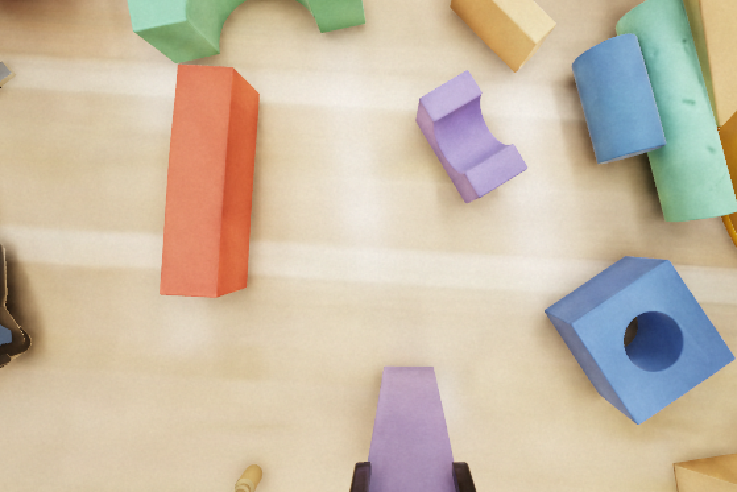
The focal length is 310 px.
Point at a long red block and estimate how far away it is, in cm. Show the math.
Location: (210, 160)
Endpoints: (202, 296), (218, 66)
Size in pixels = √((218 - 202)² + (296 - 66)²) = 231 px
Actual size ≈ 14.8 cm
Depth = focal length × actual size / size in pixels = 310 × 14.8 / 231 = 19.9 cm
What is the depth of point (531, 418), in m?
0.229
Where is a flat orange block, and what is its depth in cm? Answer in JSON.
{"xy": [510, 15], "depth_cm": 20.1}
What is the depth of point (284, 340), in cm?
23.0
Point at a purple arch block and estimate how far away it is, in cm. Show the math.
Location: (466, 131)
Endpoints: (436, 87), (497, 187)
Size in pixels = √((497 - 436)² + (187 - 87)²) = 117 px
Actual size ≈ 7.5 cm
Depth = focal length × actual size / size in pixels = 310 × 7.5 / 117 = 19.9 cm
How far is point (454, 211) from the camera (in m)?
0.234
